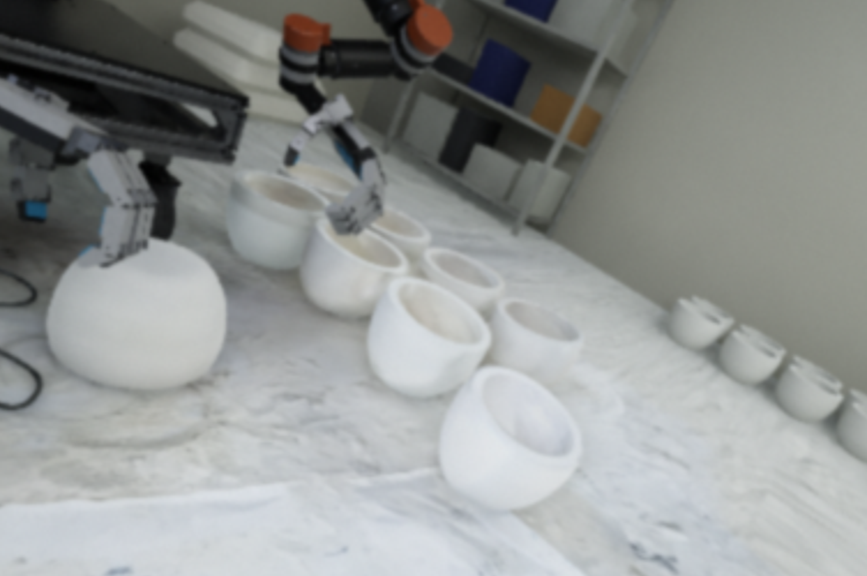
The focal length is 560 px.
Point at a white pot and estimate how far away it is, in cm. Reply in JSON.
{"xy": [506, 408], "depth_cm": 100.7}
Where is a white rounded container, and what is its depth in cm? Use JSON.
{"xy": [114, 307], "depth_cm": 74.3}
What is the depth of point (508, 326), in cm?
124.0
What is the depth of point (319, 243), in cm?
115.7
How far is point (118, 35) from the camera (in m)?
1.005
